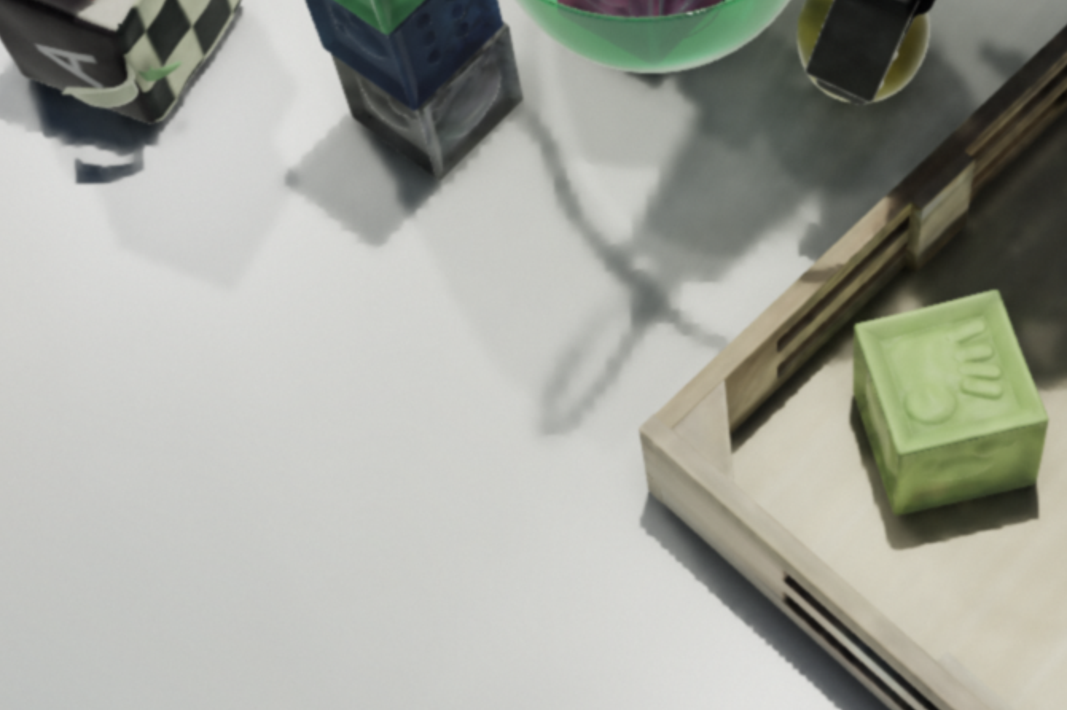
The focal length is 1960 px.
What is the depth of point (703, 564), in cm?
71.9
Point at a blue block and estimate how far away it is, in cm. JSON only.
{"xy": [419, 54], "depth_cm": 76.9}
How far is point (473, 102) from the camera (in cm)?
81.2
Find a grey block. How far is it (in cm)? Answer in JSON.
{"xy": [478, 81], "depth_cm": 80.8}
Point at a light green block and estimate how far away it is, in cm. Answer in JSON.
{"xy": [918, 368], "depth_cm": 68.9}
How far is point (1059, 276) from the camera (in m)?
0.758
